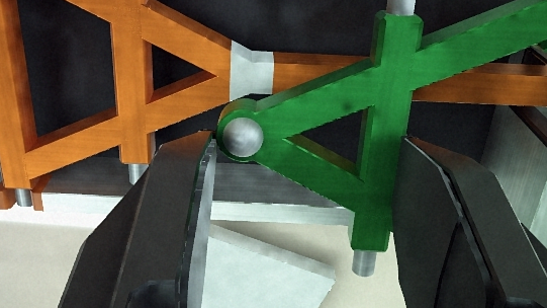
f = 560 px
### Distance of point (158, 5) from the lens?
Approx. 12.6 centimeters

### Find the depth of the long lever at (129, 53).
Approx. 12.6 centimeters

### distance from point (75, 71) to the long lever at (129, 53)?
Approx. 3.0 centimeters

